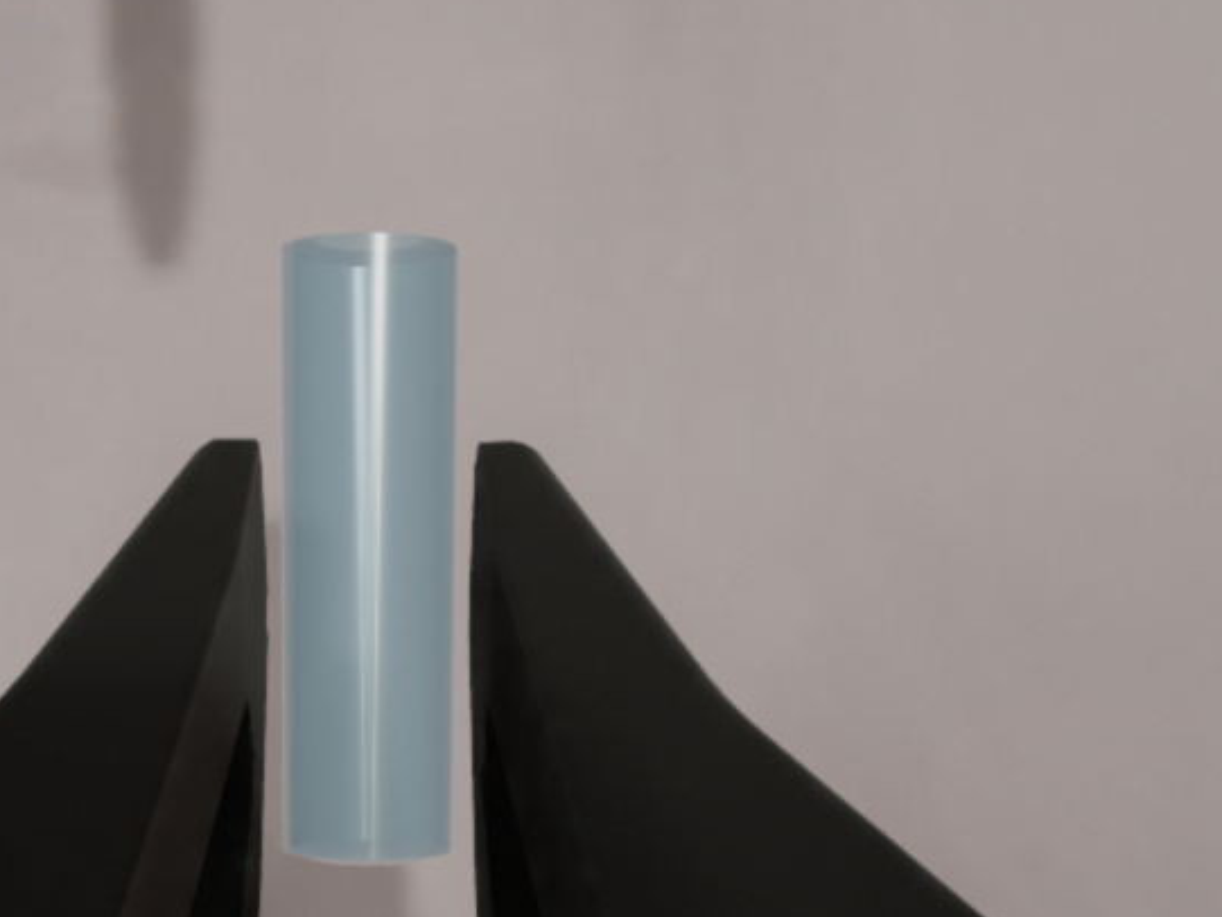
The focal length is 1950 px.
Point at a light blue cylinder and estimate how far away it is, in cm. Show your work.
Position in the image: (351, 457)
Endpoints: (369, 230), (369, 865)
Apparent span = 865 − 230 = 635 px
Real span ≈ 3.3 cm
Depth = focal length × real span ÷ apparent span = 1950 × 3.3 ÷ 635 = 10.1 cm
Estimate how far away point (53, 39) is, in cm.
18.1
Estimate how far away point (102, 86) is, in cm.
18.1
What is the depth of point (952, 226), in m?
0.181
